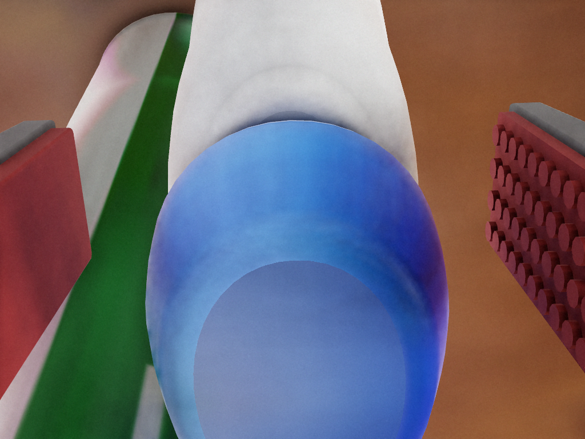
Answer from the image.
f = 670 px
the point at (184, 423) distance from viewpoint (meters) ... 0.086
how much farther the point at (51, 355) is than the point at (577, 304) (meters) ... 0.042
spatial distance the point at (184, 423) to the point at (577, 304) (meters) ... 0.050
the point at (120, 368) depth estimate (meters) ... 0.115
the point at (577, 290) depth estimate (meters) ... 0.073
